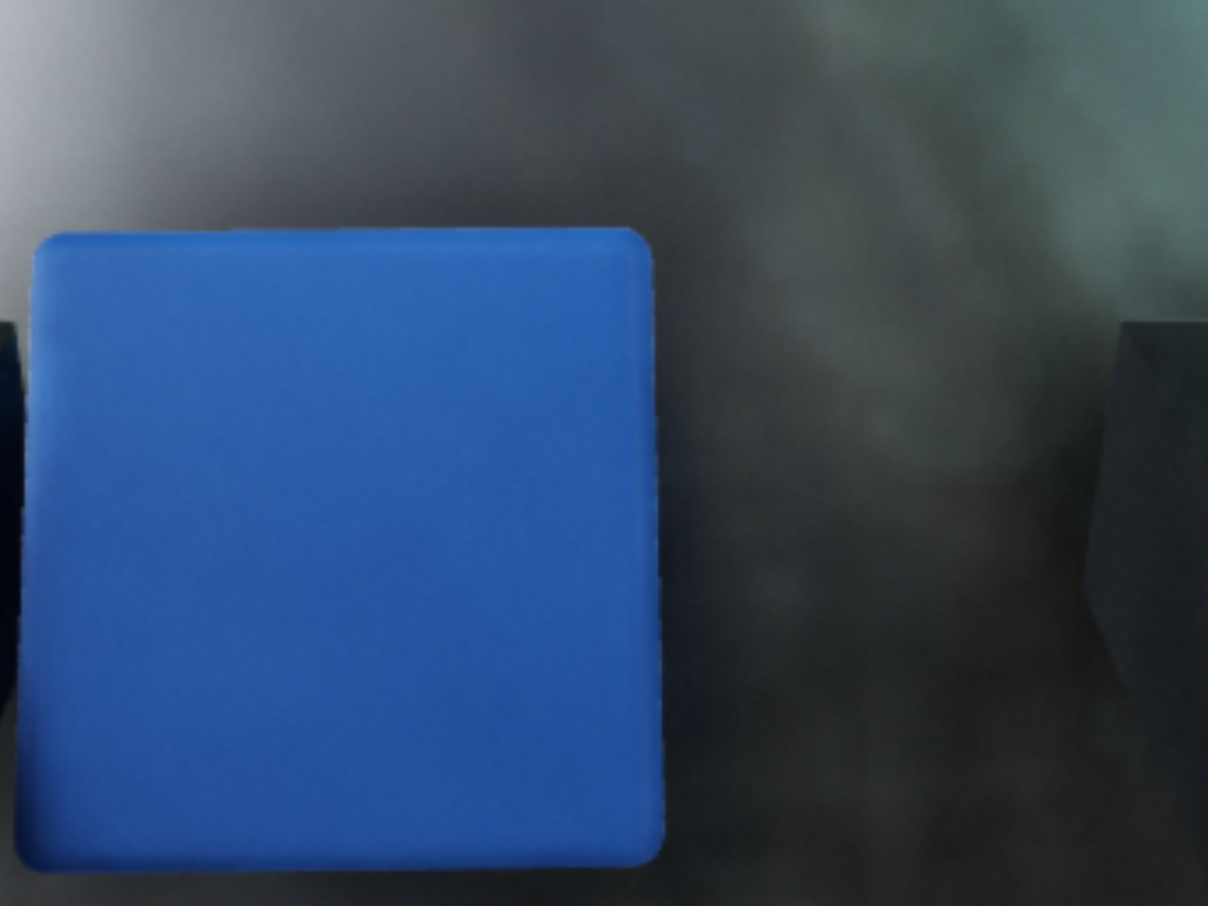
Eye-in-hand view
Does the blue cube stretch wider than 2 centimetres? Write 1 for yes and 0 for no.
1
